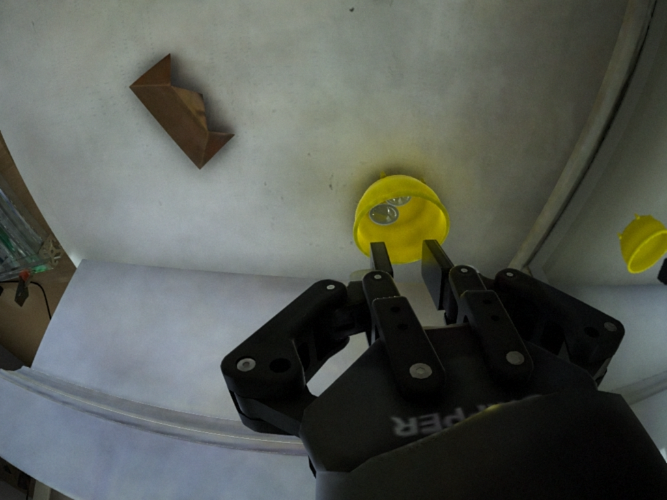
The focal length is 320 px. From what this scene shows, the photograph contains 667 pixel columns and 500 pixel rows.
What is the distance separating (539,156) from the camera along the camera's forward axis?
182 mm

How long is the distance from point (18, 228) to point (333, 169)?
44.0 centimetres

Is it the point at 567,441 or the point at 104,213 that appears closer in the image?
the point at 567,441

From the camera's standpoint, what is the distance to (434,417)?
0.213 ft

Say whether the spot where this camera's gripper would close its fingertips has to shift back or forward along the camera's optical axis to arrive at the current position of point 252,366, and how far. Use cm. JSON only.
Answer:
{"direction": "back", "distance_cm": 8.9}

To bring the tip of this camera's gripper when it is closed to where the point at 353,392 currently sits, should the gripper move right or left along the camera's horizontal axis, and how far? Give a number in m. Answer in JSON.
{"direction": "left", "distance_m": 0.032}

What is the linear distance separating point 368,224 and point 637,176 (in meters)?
0.180

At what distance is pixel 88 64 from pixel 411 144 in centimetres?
20.8

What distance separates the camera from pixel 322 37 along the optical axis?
138 millimetres

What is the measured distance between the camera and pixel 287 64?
0.148m

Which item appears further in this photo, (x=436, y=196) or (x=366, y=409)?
(x=436, y=196)

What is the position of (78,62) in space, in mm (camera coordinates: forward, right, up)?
(131, -157, 115)

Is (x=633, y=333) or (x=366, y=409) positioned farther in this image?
(x=633, y=333)

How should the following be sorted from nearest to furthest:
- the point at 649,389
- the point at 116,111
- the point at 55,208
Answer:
the point at 649,389
the point at 116,111
the point at 55,208

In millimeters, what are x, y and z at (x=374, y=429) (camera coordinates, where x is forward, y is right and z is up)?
(64, 9, -40)

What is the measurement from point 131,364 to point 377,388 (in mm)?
219

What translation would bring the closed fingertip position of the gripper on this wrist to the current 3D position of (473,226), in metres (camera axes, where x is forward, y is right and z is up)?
(0.061, 0.071, 0.022)

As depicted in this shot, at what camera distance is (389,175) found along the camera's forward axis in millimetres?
201

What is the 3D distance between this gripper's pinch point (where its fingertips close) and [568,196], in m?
0.140

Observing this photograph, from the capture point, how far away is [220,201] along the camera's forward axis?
0.713 feet

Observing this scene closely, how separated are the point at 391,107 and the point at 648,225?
0.537 feet

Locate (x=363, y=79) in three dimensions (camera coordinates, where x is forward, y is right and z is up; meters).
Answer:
(0.155, 0.016, 0.090)

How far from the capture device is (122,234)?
9.49 inches

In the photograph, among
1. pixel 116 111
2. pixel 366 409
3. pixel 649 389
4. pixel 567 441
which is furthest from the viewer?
pixel 116 111

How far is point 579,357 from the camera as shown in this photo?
0.255 feet

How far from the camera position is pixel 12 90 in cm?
13.1

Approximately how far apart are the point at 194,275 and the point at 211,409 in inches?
4.82
